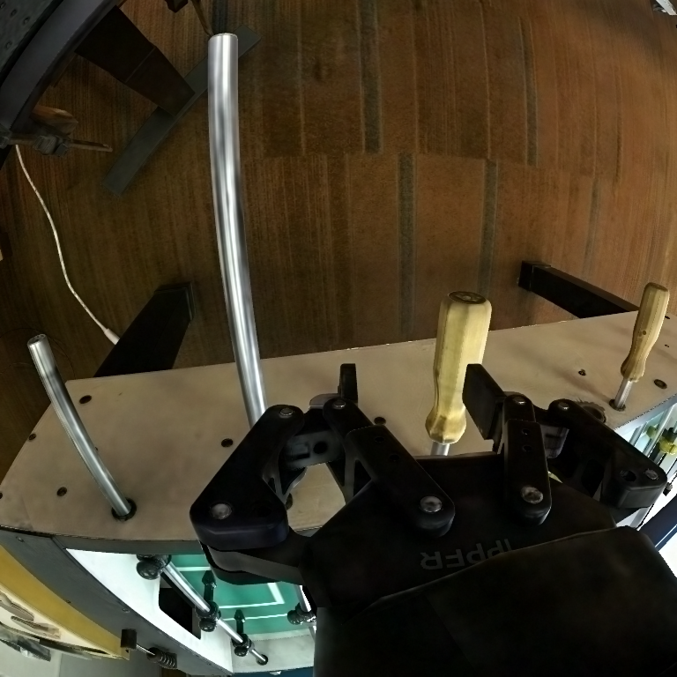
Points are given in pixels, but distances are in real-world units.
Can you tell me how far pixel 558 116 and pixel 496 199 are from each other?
1.587ft

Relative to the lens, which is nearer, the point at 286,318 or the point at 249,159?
the point at 249,159

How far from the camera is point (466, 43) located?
2.540ft

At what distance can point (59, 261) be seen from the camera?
0.82m

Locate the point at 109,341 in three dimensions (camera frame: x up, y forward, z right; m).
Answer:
(-0.010, 0.975, -0.768)

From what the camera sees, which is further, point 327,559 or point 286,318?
point 286,318

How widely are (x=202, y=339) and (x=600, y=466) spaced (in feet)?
3.60

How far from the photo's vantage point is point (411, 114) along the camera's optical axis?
0.87m

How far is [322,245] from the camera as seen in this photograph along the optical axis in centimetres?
100.5

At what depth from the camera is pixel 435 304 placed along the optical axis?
118.1cm

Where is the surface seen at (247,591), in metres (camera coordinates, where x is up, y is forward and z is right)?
(-0.460, 0.492, -0.166)

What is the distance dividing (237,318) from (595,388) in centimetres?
48.6

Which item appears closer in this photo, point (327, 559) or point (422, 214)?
point (327, 559)

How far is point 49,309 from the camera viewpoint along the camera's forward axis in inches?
34.24

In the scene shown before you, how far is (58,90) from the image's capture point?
1.907 feet

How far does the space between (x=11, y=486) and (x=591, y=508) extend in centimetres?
49.0

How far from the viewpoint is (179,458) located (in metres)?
0.32
